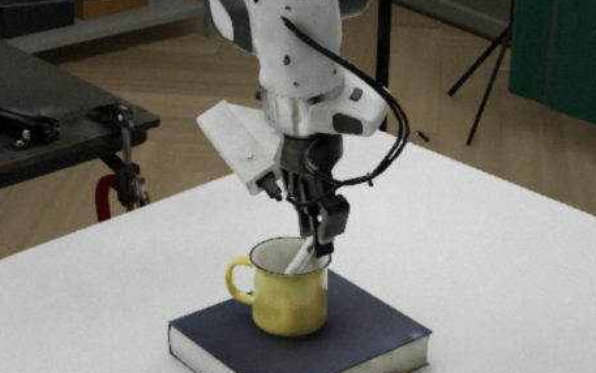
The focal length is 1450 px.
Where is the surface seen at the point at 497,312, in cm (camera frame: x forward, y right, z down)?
(183.5, 25.3, 16.0)

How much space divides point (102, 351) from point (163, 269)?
0.21 meters

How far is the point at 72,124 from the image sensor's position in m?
2.13

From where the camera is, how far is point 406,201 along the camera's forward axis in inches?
83.72

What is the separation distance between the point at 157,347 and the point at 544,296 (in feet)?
1.66

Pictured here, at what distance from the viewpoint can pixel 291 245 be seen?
5.671 feet

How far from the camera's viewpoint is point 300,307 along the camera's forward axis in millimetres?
1669

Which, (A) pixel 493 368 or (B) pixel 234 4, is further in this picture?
(A) pixel 493 368

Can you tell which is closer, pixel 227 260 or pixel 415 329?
pixel 415 329

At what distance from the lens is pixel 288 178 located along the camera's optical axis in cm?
162.0

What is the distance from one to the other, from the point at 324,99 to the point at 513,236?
652mm

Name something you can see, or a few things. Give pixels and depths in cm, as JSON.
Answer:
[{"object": "yellow mug", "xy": [274, 283], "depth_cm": 165.9}, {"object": "book", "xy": [378, 346], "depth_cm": 167.3}]

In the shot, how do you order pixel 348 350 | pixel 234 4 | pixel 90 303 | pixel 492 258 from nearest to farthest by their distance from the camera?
pixel 234 4
pixel 348 350
pixel 90 303
pixel 492 258

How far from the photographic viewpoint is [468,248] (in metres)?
1.99

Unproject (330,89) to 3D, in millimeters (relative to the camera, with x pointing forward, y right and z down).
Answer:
(1456, 33, -98)

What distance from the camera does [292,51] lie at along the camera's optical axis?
1.42m

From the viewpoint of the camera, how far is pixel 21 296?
1.86 m

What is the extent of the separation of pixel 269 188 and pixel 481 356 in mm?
446
